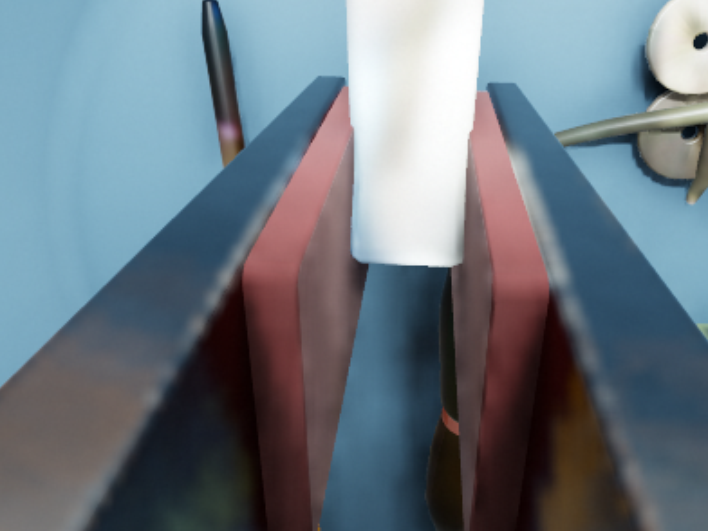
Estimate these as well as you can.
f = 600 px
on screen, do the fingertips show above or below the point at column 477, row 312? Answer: Above
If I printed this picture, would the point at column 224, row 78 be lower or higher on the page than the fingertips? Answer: Higher
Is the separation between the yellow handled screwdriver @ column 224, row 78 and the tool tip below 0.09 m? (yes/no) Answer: Yes
